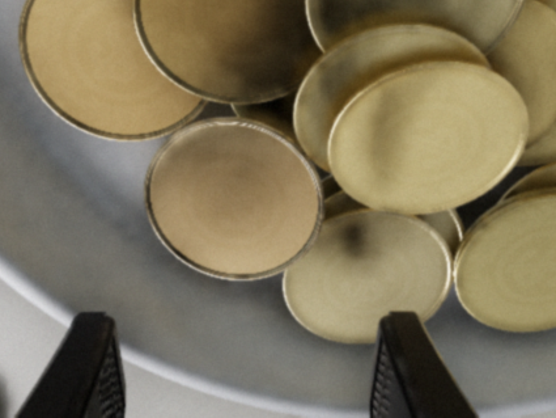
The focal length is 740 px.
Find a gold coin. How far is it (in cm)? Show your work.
Location: (406, 160)
Opposite edges: (328, 136), (527, 136)
Apparent span = 527 - 328 = 199 px
Real span: about 3.4 cm
Distance = focal length * real span / apparent span = 740 * 3.4 / 199 = 12.6 cm
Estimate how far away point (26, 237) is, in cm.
13.2
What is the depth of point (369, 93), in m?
0.12
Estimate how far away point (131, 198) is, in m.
0.14
